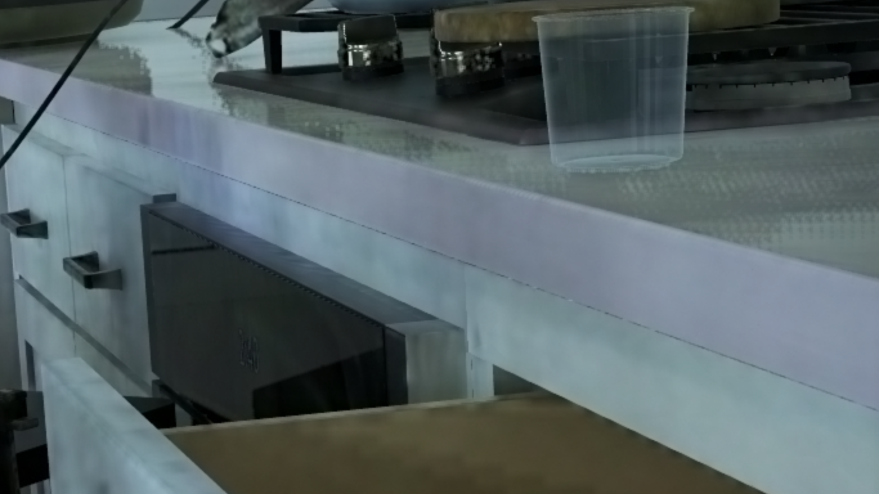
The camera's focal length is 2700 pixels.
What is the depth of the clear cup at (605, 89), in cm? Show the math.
Actual size ≈ 6.0 cm
Edges: (544, 93), (685, 84)
Size in the image = √((685 - 544)² + (93 - 84)²) = 141 px
Distance = focal length · actual size / size in the image = 2700 · 6.0 / 141 = 114.9 cm
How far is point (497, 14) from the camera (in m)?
1.348
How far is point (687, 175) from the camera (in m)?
1.108
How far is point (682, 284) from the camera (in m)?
0.925
